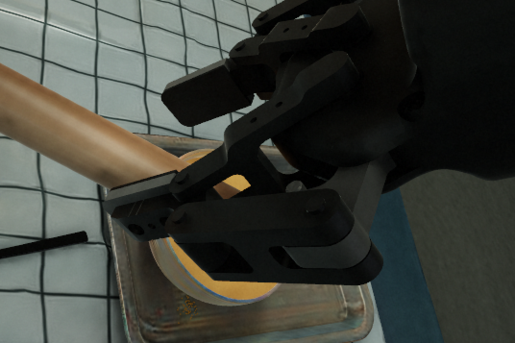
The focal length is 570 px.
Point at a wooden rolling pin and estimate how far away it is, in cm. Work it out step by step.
Location: (20, 100)
Edges: (3, 134), (32, 79)
Apparent span = sqrt((32 - 3)^2 + (134 - 79)^2) = 62 px
Real span: about 2.7 cm
Distance = focal length * real span / apparent span = 570 * 2.7 / 62 = 24.8 cm
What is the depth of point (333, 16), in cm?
18.4
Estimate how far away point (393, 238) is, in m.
0.600
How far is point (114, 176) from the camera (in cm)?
24.2
